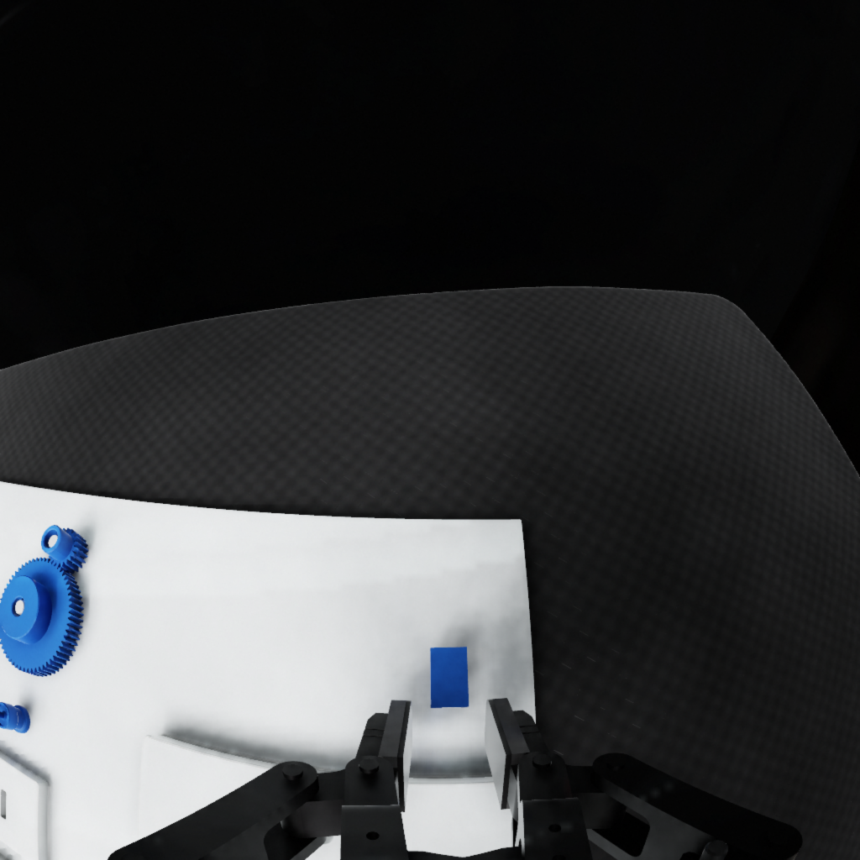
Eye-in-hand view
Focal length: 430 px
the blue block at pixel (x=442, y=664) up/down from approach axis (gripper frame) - up: 0.9 inches
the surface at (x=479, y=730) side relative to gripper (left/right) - right
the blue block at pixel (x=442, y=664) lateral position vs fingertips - left: 0.1 inches
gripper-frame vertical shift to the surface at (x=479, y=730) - down: 0.4 inches
